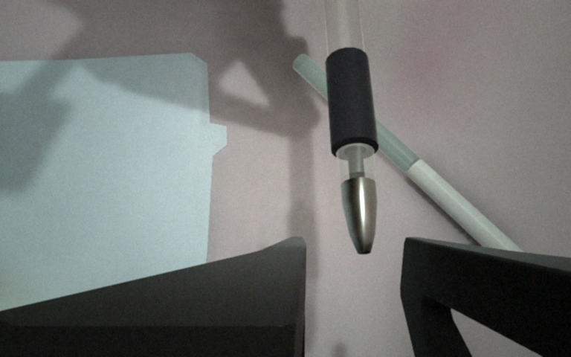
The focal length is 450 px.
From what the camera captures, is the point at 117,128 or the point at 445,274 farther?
the point at 117,128

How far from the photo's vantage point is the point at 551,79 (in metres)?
0.209

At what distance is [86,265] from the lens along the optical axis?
168mm

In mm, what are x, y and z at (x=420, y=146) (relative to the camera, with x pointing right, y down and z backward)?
(58, -14, -194)

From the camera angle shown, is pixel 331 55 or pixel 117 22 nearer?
pixel 331 55

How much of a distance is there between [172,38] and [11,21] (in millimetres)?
83

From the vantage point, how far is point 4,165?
0.617 ft

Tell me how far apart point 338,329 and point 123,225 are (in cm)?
9.0

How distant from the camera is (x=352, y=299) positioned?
6.47 inches

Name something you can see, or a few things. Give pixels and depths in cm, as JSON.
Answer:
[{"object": "silver pen tip cone", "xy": [355, 193], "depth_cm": 9.7}, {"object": "pen barrel", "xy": [469, 215], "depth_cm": 17.0}]

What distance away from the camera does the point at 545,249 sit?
0.172m

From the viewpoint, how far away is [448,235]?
17.5cm

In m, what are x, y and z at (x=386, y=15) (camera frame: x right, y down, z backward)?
(0.051, -0.082, -0.228)

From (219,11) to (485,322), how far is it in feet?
0.683

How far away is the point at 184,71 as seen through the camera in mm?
210

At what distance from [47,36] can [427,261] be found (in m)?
0.219

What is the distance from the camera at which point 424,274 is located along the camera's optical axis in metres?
0.083

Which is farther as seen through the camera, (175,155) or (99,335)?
(175,155)
